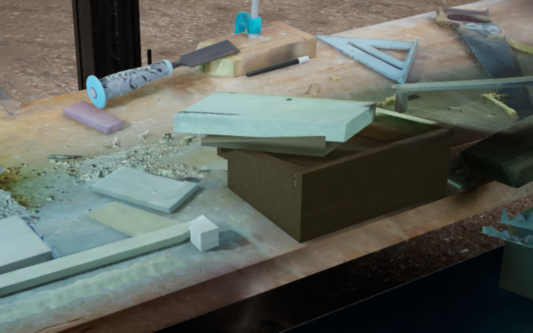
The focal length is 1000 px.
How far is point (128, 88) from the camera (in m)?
1.506
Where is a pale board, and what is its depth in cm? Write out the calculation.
Position in the image: (218, 113)
Edge pixels: (174, 117), (360, 130)
Apparent span = sqrt((360 - 174)^2 + (130 - 117)^2) = 186 px
Actual span ≈ 23.4 cm
Depth = focal length * actual span / apparent span = 1000 * 23.4 / 186 = 125.8 cm
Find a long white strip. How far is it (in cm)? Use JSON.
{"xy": [136, 244], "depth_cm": 114.1}
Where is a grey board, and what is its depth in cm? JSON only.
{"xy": [147, 186], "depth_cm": 126.7}
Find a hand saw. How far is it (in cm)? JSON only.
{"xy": [486, 50], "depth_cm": 172.3}
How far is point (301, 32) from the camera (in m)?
1.701
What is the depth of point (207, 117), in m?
1.231
